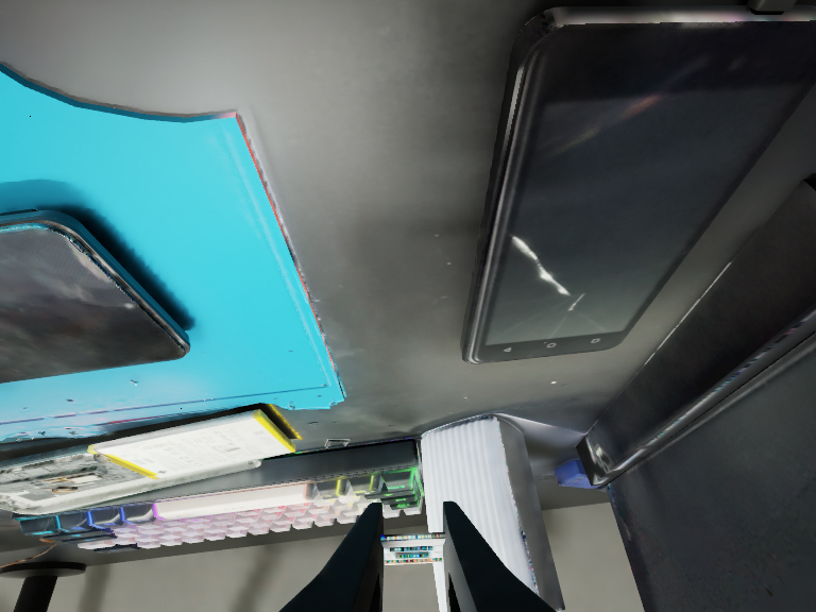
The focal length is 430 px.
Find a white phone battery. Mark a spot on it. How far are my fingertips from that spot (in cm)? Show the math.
Where the fingertips would meet: pixel (412, 522), depth ≈ 10.6 cm
White phone battery: pixel (204, 446), depth ≈ 25.7 cm
Ahead = object depth - fingertip depth = 25.7 - 10.6 = 15.1 cm
Right of the fingertips ≈ -12.2 cm
Down from the fingertips ≈ 3.1 cm
Total distance = sqrt(ahead^2 + right^2 + down^2) = sqrt(15.1^2 + (-12.2)^2 + 3.1^2) = 19.7 cm
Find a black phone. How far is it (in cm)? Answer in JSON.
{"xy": [599, 227], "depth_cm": 14.1}
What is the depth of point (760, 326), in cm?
17.2
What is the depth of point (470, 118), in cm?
11.7
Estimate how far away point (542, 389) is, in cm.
27.0
